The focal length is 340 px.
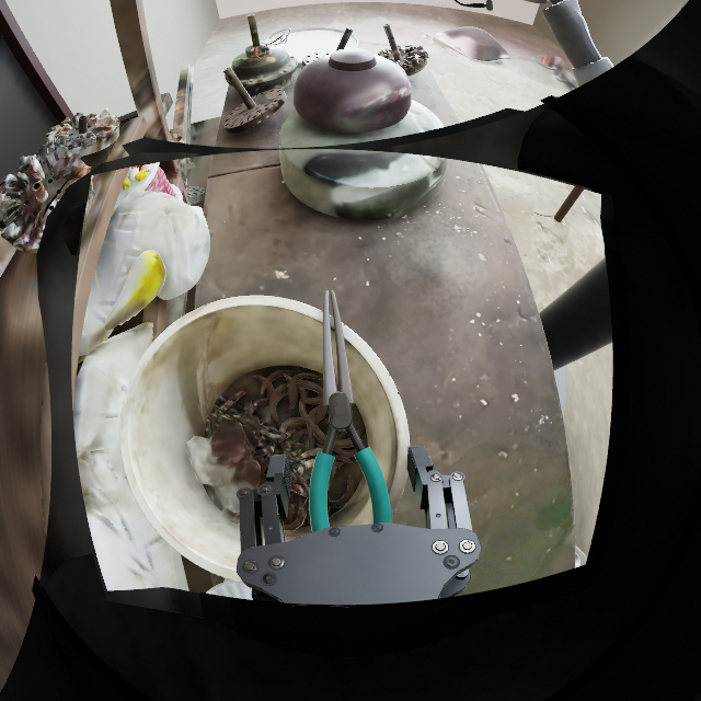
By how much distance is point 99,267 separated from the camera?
32.3cm

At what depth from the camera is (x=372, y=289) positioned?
45.1 centimetres

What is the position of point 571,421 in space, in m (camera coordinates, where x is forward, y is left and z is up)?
(1.206, -0.921, -0.295)

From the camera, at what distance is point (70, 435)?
0.012 meters

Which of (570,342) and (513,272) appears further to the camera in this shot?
(570,342)

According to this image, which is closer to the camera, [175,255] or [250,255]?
[175,255]

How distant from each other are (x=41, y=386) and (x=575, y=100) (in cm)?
37.8

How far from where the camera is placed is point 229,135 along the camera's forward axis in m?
0.553

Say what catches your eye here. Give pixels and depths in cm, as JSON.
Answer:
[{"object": "jagged round disc", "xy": [410, 53], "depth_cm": 56.8}, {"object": "needle nose pliers", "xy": [368, 460], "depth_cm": 19.6}, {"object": "purple rounded shell", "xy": [363, 88], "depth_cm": 36.9}, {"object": "brown slotted disc", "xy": [248, 110], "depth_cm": 53.0}]

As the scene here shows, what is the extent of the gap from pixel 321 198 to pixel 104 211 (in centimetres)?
29.0

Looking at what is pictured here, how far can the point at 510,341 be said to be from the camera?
0.431m

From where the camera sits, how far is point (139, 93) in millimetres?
278

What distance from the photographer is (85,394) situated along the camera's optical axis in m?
0.270

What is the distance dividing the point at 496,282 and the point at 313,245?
26.8 cm

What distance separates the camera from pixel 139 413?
0.221m

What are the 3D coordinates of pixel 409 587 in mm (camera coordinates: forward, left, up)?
(94, -19, -79)

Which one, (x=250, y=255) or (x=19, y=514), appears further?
(x=250, y=255)

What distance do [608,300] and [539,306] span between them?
1.054 m
